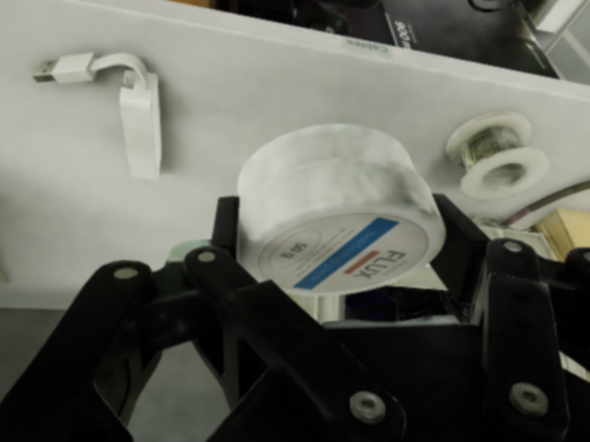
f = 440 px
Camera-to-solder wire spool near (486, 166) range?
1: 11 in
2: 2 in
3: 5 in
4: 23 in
1
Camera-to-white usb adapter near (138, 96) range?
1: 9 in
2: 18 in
1
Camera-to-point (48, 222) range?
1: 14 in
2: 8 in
1
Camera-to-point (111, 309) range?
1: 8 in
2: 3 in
2
